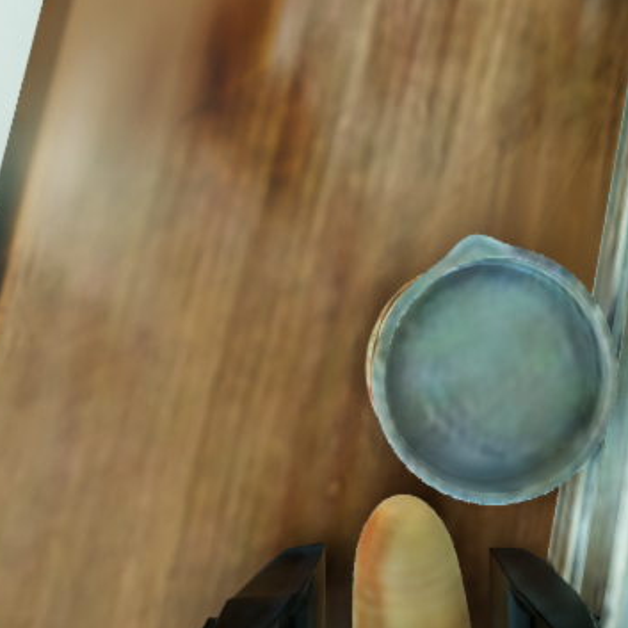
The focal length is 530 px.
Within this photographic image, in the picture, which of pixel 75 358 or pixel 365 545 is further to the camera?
pixel 75 358

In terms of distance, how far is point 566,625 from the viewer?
0.106 meters

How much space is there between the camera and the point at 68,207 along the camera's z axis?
16.6 cm

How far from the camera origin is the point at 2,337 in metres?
0.166

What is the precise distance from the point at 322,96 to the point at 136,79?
0.180 feet

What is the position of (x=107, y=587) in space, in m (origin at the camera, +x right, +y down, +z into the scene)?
(-0.056, 0.077, 0.166)

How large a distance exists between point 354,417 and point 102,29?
5.42 inches

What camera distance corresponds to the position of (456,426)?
14.0 centimetres

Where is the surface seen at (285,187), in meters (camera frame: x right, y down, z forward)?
(-0.007, -0.039, 0.165)

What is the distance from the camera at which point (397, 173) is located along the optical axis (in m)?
0.164

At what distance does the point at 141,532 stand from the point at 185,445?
27 millimetres

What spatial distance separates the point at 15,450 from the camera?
166 millimetres

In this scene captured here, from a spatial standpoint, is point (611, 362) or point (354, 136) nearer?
point (611, 362)

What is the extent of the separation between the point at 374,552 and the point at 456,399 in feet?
0.148

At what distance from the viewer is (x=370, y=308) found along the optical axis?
16.5 cm

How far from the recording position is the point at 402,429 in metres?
0.140
